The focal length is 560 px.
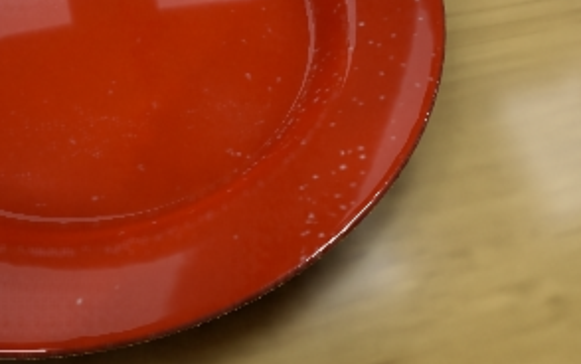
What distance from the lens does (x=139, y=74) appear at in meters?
0.213

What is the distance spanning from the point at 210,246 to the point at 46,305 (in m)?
0.047

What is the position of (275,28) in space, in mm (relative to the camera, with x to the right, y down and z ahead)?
(-5, -59, 228)

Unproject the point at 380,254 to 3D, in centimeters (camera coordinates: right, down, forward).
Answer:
(3.1, 2.5, 18.6)

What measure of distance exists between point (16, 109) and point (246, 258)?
0.103 m

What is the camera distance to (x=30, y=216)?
7.28 inches

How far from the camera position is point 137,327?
0.484ft

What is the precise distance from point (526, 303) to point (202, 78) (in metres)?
0.140

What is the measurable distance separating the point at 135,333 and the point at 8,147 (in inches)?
3.53

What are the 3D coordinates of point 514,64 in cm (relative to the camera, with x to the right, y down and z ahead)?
(9.1, -4.7, 22.7)

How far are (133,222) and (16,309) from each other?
4.4cm

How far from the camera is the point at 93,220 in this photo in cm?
18.5

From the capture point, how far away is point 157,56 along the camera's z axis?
0.217 metres

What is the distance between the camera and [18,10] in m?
0.223

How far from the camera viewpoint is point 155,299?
6.04 inches

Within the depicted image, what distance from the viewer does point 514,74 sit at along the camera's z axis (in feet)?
0.738

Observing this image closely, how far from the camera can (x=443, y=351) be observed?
0.561 ft
